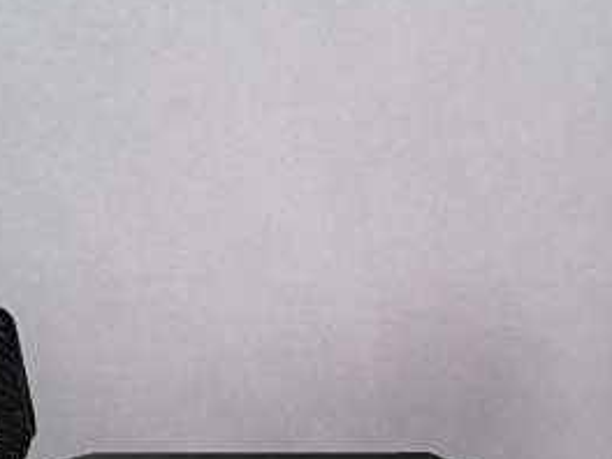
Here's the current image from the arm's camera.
Input: What is the true 3D distance from point column 45, row 179 to point column 147, row 144? Tell me briefly.
Output: 22 mm or so.
Input: From the camera, how far is point column 511, row 181? Tell me briefly.
Output: Approximately 182 mm.
Input: Based on this photo, what's the distance between point column 130, row 339 and point column 594, row 328? Tell me briefly.
Output: The distance is about 99 mm.
Input: How far is point column 309, row 385 located from point column 453, row 56? Tell me briefly.
Output: Roughly 75 mm.
Input: From the camera, how far is point column 45, row 179? Tell me briefly.
Output: Depth: 192 mm.
